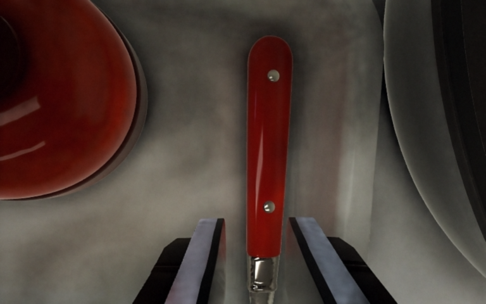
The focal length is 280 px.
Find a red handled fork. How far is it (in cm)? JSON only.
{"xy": [266, 140], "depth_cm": 10.8}
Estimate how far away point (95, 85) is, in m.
0.073
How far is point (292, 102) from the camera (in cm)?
12.2
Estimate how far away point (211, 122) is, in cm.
11.3
